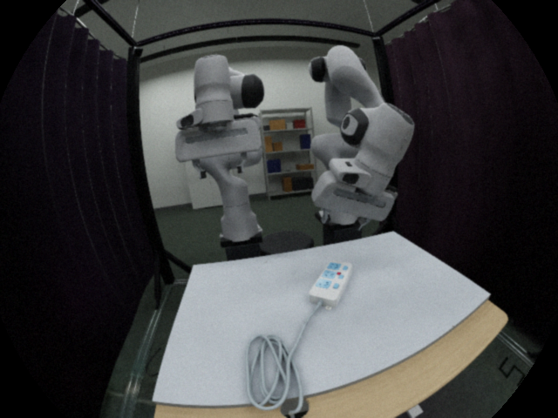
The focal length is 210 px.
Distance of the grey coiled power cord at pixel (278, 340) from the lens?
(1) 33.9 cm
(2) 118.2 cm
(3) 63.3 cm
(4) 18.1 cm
1
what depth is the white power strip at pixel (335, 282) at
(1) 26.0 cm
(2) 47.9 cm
2
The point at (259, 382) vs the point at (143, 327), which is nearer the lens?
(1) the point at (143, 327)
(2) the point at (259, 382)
2
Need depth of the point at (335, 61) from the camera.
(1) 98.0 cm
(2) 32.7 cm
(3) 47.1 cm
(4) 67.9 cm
3
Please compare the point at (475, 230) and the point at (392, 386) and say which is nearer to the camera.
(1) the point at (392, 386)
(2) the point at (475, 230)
1
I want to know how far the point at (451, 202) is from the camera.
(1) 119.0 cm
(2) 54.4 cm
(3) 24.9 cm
1
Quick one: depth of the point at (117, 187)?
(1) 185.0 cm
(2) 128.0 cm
2
